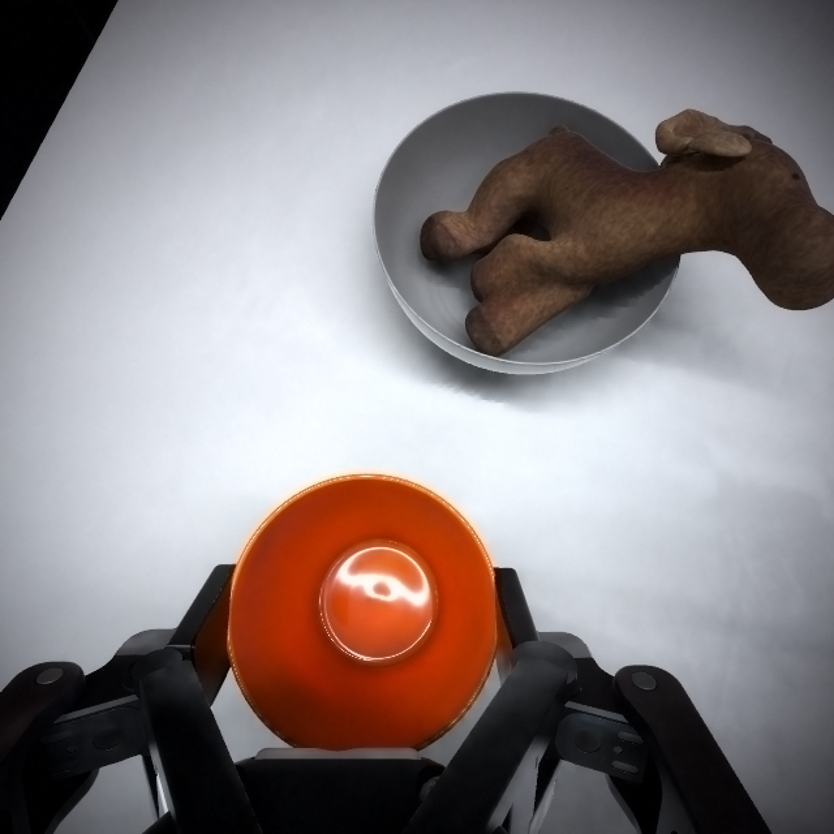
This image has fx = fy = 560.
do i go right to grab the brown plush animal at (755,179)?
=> Yep
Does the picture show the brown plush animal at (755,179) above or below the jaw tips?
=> Above
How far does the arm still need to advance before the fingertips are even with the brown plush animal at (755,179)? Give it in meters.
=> 0.110
